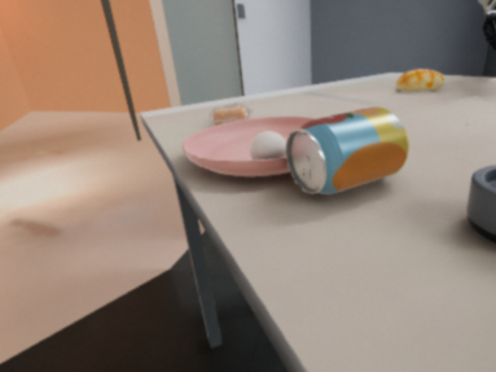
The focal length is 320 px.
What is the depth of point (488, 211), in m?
0.20
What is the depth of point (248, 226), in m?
0.25
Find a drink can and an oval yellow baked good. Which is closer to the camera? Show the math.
Drink can: at (311, 165), depth: about 26.8 cm
Oval yellow baked good: at (412, 77), depth: about 69.5 cm
Comparison: 26.8 < 69.5
Answer: drink can
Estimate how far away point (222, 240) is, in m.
0.24
